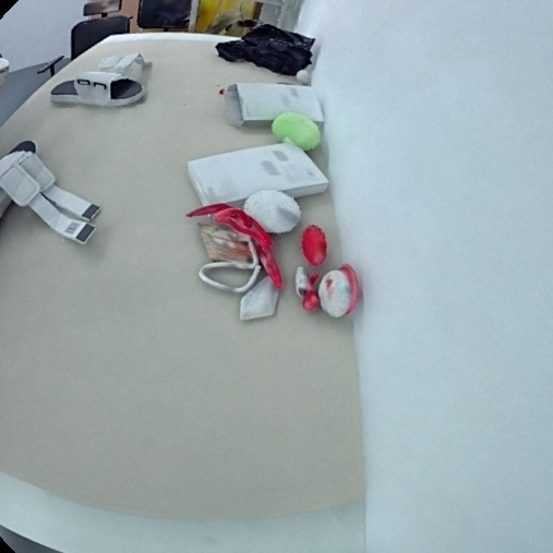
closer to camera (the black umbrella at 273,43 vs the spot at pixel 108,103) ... the spot at pixel 108,103
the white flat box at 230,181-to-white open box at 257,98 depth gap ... 3.4 in
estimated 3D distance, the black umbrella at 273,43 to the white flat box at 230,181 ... 21.7 in
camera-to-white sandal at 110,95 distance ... 15.7 in
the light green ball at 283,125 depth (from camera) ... 16.3 in
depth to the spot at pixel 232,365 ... 10.7 in
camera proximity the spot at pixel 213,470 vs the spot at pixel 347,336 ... the spot at pixel 213,470
